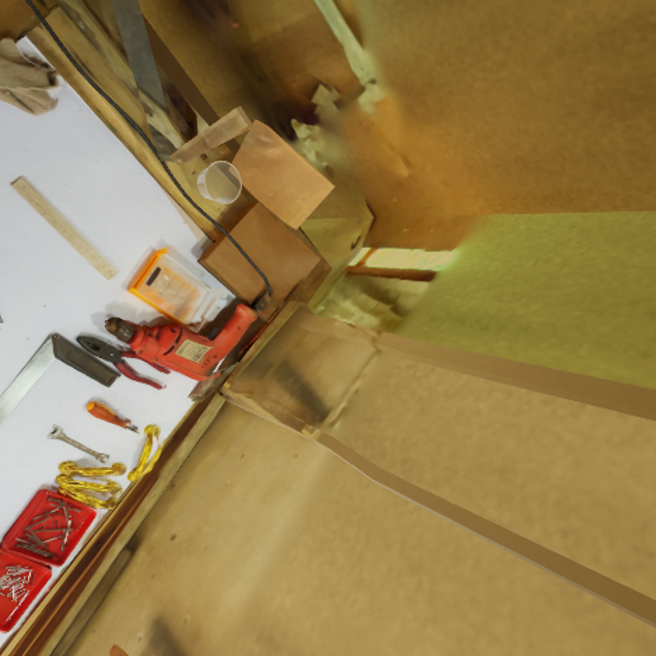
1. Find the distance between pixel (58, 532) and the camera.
95.2 centimeters
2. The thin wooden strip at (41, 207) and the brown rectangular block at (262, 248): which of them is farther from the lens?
the brown rectangular block
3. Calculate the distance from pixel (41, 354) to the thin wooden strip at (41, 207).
24.4 centimeters
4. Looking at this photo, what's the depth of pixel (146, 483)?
103.6 centimeters
